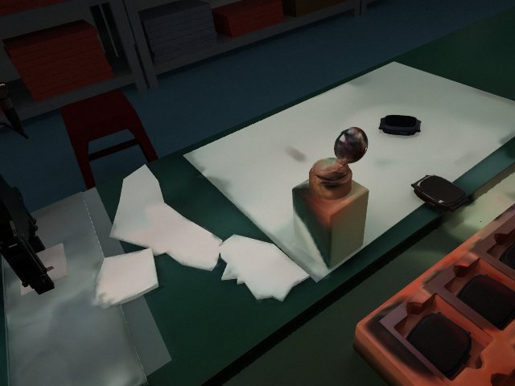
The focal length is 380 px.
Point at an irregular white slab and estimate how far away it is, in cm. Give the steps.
Position in the image: (129, 282)
Opposite edges: (96, 284), (155, 271)
Size in pixels = √((155 - 96)² + (284 - 271)²) = 60 px
Actual size ≈ 6.2 cm
Distance from the camera = focal length × actual size / size in pixels = 380 × 6.2 / 60 = 39.3 cm
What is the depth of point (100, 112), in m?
1.44
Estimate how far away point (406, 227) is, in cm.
42.3
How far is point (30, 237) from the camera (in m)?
0.41
